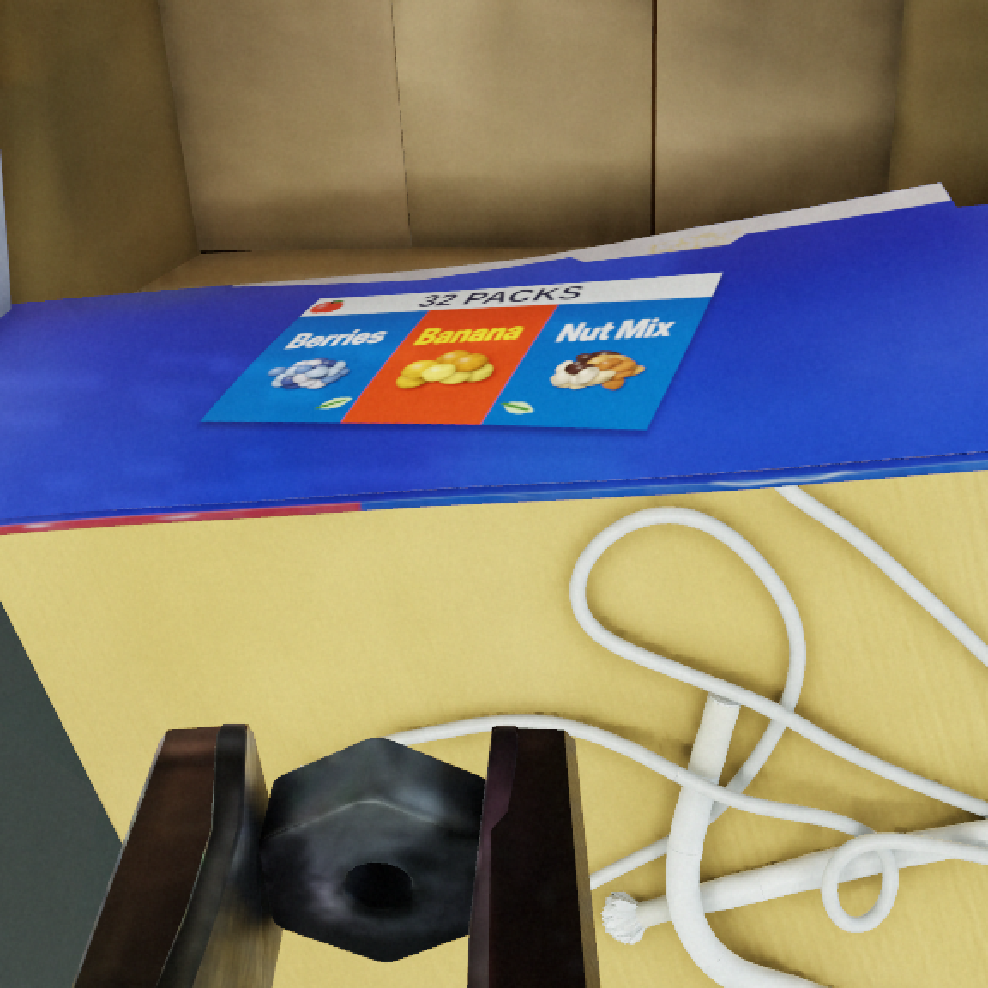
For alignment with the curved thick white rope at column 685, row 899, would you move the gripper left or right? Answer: right
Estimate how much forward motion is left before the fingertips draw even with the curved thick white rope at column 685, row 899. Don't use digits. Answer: two hundred thirty-seven millimetres
